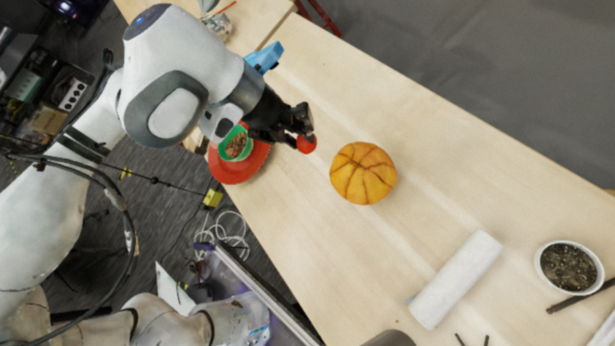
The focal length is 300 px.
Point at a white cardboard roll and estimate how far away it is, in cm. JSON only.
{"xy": [474, 252], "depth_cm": 53.7}
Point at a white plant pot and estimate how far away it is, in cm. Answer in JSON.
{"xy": [575, 268], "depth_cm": 47.5}
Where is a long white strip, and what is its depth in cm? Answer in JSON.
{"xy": [612, 323], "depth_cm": 45.2}
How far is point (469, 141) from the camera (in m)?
0.649
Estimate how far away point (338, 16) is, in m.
2.245
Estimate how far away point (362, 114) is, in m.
0.798
